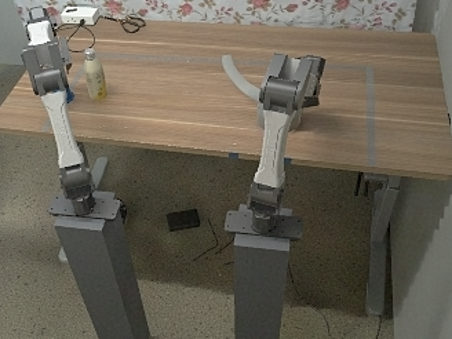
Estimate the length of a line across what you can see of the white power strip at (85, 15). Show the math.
Actual span ~ 15.9 cm
Edges: (60, 15), (99, 15)
Span in the image = 99 - 60 = 39 px
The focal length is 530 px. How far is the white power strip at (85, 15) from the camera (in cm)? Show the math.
Distance from the camera = focal length * actual span / span in the image = 530 * 15.9 / 39 = 216.1 cm
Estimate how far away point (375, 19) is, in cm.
200.3
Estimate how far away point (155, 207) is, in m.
2.620
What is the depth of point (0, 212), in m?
2.693
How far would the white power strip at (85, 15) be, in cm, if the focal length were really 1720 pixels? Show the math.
Distance from the camera = focal length * actual span / span in the image = 1720 * 15.9 / 39 = 701.2 cm
